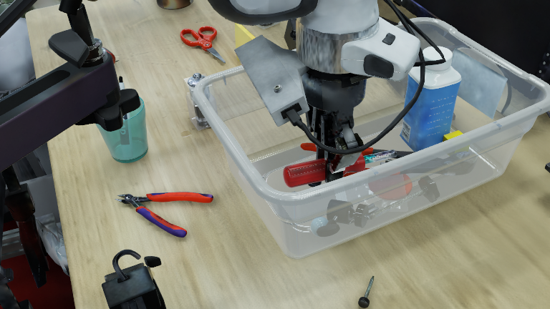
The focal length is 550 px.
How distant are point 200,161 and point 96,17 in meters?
0.570

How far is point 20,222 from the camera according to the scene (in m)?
0.955

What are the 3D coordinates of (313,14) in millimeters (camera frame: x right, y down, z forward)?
(38, -138, 544)

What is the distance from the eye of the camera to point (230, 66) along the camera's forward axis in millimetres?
1024

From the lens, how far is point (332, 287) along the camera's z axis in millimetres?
637

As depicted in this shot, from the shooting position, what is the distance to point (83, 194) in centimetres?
77.6

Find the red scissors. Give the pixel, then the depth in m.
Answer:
(206, 44), 1.064 m

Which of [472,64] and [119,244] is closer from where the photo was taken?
[119,244]

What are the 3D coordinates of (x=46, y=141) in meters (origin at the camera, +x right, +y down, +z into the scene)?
(-0.126, -0.007, 0.304)

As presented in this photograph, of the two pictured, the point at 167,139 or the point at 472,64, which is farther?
the point at 167,139

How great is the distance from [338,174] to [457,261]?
0.177 meters

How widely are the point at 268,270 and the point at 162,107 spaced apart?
0.393m

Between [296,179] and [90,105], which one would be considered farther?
[296,179]

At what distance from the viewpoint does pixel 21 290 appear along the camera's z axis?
162.8 centimetres

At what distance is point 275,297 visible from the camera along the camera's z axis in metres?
0.630

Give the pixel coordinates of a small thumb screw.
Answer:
(364, 303)

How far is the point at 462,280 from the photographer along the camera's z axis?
636mm

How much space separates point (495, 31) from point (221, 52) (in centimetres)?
49.3

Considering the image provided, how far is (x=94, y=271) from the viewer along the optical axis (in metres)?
0.671
